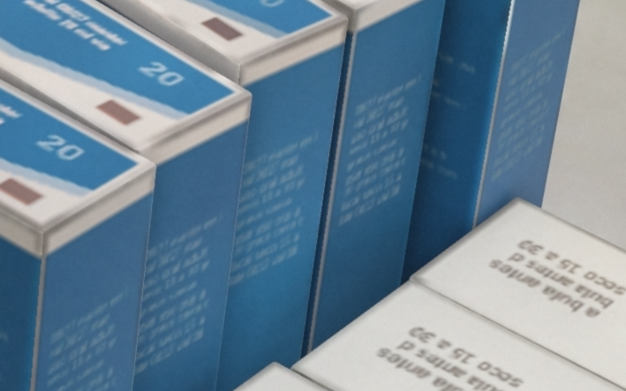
Question: Find the distance between pixel <562, 289> and the camera. [centimeters] Just the number.
Answer: 55.4

Question: what's the real distance pixel <562, 289> to pixel <92, 88>
[centimeters] Just the number.
Answer: 9.9

Question: What depth would a depth sensor at the camera report for pixel <303, 185> in centimeters? Just the number.
Answer: 53.3

